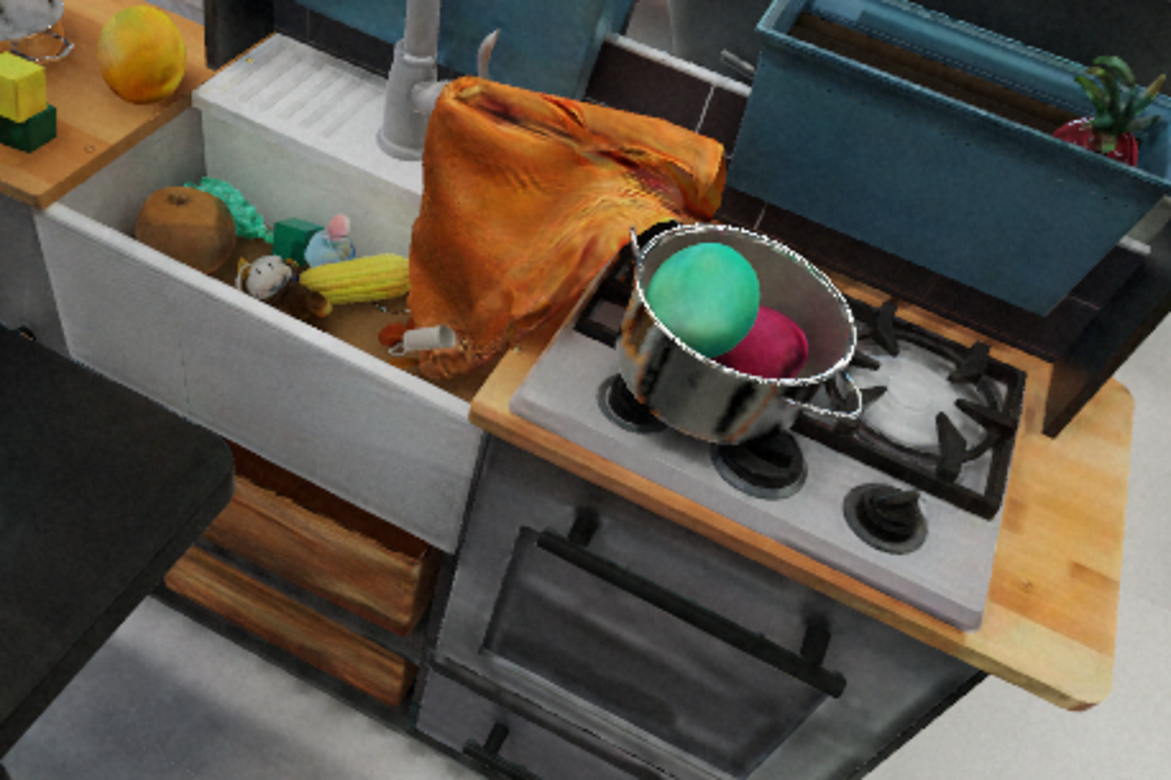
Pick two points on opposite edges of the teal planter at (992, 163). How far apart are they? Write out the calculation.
True size ≈ 24.4 cm
Opposite edges: (754, 76), (1141, 219)
Apparent size = √((1141 - 754)² + (219 - 76)²) = 413 px
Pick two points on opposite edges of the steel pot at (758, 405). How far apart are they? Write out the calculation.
True size ≈ 12.8 cm
Opposite edges: (621, 324), (856, 348)
Apparent size = √((856 - 621)² + (348 - 324)²) = 236 px
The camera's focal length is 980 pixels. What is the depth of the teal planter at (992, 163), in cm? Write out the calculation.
Depth = focal length · true size / apparent size = 980 · 24.4 / 413 = 57.9 cm
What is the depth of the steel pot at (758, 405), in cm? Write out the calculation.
Depth = focal length · true size / apparent size = 980 · 12.8 / 236 = 53.2 cm
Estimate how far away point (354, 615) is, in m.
0.911
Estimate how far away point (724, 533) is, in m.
0.571
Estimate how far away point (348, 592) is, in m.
0.880
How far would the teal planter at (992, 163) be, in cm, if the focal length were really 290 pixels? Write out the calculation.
Depth = focal length · true size / apparent size = 290 · 24.4 / 413 = 17.1 cm
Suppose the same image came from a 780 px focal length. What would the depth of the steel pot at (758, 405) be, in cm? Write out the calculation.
Depth = focal length · true size / apparent size = 780 · 12.8 / 236 = 42.3 cm
